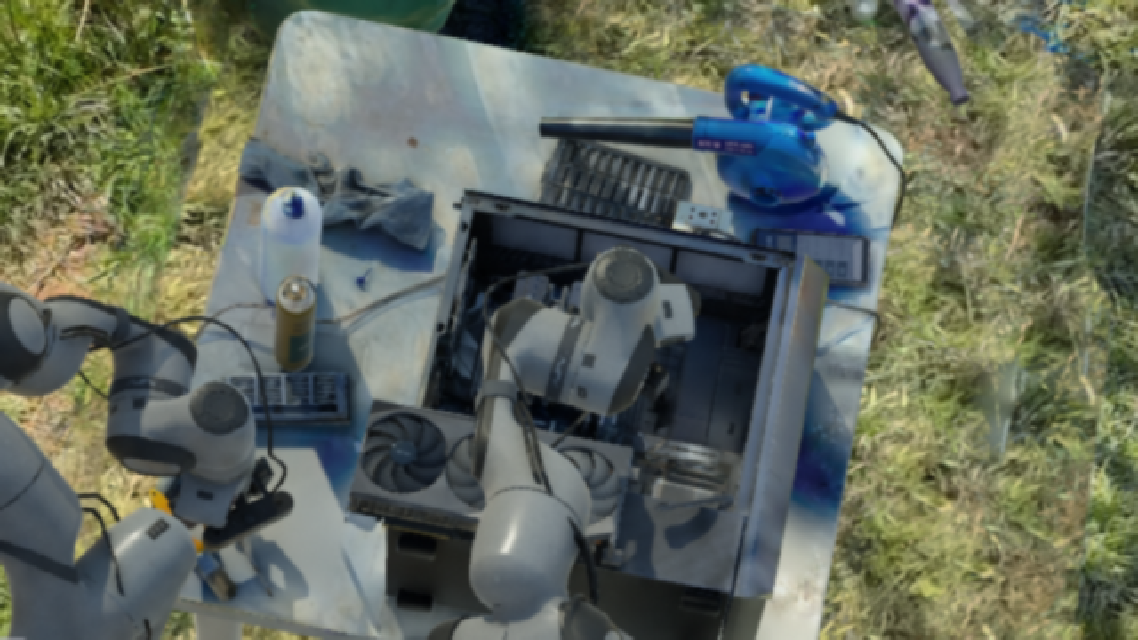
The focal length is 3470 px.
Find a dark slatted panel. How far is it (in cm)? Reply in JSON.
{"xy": [665, 217], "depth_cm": 469.5}
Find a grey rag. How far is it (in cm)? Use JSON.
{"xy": [392, 200], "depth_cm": 464.7}
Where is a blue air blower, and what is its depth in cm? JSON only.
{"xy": [770, 168], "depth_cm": 461.7}
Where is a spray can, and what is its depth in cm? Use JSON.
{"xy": [303, 303], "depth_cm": 440.3}
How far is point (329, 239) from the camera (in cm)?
466.3
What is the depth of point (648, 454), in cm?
449.9
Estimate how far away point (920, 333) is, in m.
5.446
